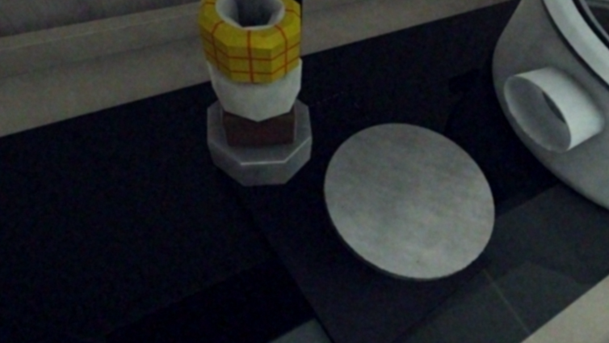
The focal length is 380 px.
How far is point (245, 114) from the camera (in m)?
0.126
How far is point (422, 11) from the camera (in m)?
0.486
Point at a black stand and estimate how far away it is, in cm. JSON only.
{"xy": [408, 243], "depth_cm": 21.2}
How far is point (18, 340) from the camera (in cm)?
24.0
